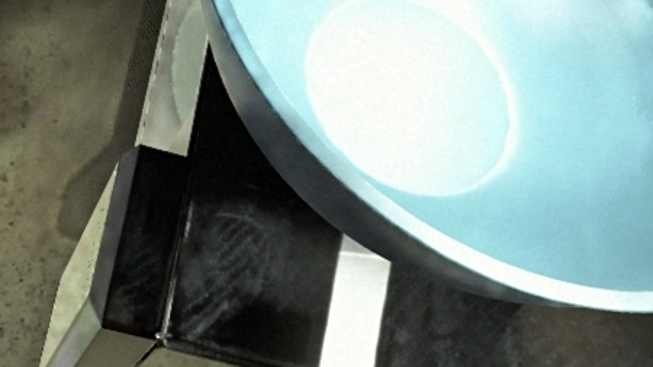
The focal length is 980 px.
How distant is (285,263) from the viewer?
45.2cm

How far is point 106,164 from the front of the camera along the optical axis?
74.1cm

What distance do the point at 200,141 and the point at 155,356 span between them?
0.330 ft

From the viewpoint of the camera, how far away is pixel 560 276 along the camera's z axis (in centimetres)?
44.5

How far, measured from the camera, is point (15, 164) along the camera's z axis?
28.08 inches

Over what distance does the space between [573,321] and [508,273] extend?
6.74 inches

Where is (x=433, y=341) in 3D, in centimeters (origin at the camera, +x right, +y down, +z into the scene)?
(4.7, 7.1, 46.6)

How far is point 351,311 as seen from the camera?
0.456 meters

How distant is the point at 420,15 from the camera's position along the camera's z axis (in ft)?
1.759

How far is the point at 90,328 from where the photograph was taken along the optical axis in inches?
17.06

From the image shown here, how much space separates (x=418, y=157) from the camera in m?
0.499

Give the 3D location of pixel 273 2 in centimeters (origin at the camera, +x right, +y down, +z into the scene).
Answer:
(-2.6, -9.0, 48.6)

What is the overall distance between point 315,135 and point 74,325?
19.7 cm

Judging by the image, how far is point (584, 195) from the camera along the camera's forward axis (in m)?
0.499

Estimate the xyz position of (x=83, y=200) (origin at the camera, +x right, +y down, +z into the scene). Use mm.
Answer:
(-181, 14, 723)
